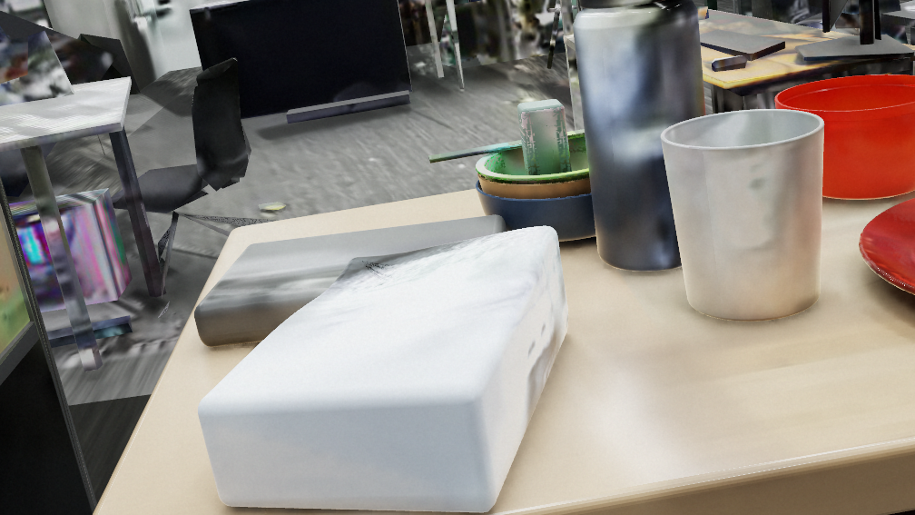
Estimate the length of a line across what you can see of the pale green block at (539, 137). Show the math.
Real size ≈ 3.9 cm
Edge pixels: (521, 140), (567, 134)
Size in the image = √((567 − 521)² + (140 − 134)²) = 46 px
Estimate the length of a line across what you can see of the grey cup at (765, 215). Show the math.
Real size ≈ 9.1 cm
Edge pixels: (673, 215), (821, 215)
Size in the image = 821 − 673 = 148 px
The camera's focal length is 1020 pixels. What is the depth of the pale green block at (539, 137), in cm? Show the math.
Distance from the camera = focal length × real size / size in the image = 1020 × 3.9 / 46 = 86.5 cm
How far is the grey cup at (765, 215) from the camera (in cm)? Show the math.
Distance from the camera = focal length × real size / size in the image = 1020 × 9.1 / 148 = 62.7 cm
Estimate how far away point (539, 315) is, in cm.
58.3
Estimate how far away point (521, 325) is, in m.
0.541
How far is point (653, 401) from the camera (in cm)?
56.5
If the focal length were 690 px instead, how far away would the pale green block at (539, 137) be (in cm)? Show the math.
Distance from the camera = focal length × real size / size in the image = 690 × 3.9 / 46 = 58.5 cm
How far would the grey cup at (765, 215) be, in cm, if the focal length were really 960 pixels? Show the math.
Distance from the camera = focal length × real size / size in the image = 960 × 9.1 / 148 = 59.0 cm
